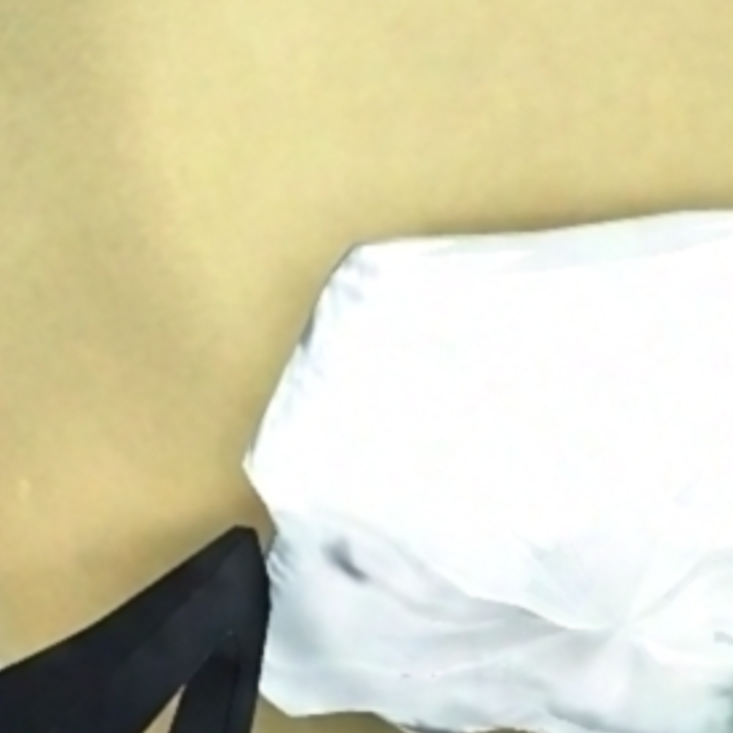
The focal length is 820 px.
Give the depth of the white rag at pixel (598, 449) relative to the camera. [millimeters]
About 94 mm.
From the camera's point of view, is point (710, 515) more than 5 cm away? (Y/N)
Y.
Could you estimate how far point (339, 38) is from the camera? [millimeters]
About 120 mm.
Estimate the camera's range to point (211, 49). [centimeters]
About 12.5 cm.
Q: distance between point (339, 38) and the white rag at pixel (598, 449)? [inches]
About 2.9 in.
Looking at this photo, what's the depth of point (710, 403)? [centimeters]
About 8.8 cm.
